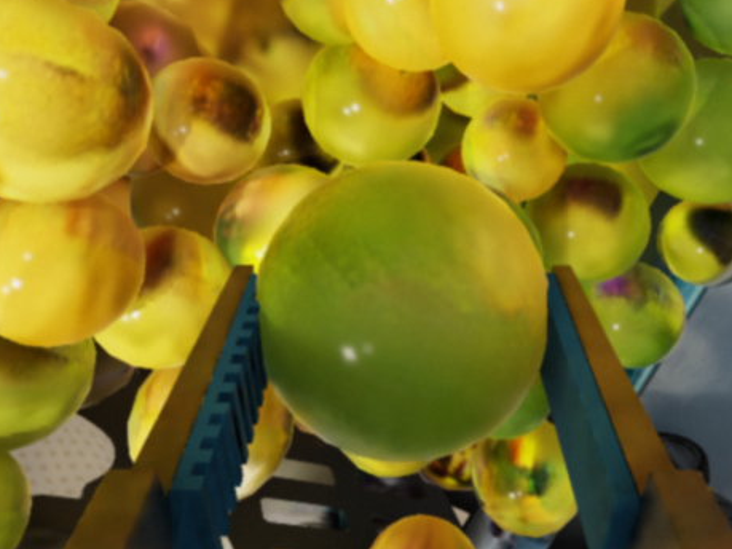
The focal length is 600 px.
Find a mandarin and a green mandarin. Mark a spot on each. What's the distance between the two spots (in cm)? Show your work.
Mandarin: at (15, 243), depth ≈ 14.0 cm
Green mandarin: at (412, 308), depth ≈ 9.1 cm
Gap in the image plane ≈ 9.2 cm
Depth gap = 14.0 - 9.1 = 4.9 cm
Total distance = sqrt(gap in the image plane^2 + depth gap^2) = sqrt(9.2^2 + 4.9^2) = 10.4 cm
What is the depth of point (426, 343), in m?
0.091
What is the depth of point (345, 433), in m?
0.099
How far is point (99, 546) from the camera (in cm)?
6.2
